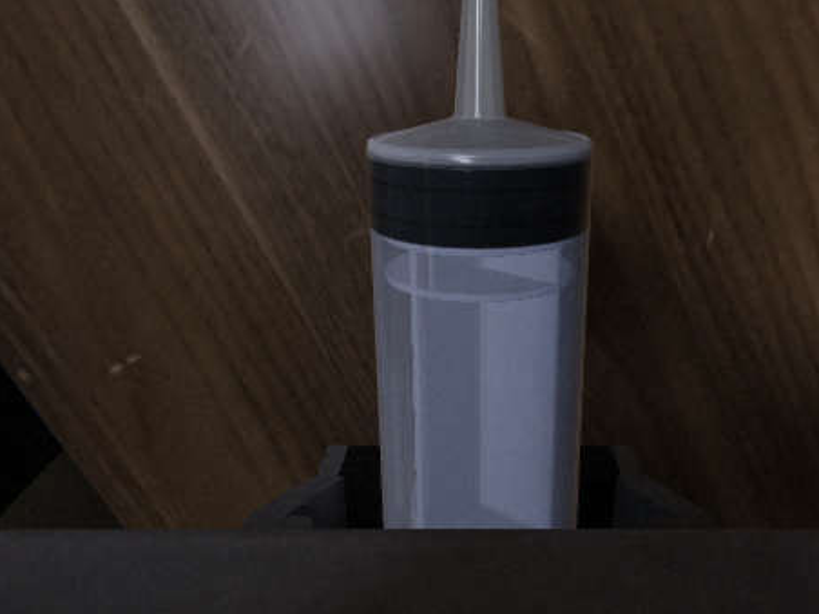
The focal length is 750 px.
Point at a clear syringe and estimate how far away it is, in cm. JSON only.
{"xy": [473, 200], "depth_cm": 13.8}
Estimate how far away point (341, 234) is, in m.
0.248
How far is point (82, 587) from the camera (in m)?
0.125
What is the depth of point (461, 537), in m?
0.138
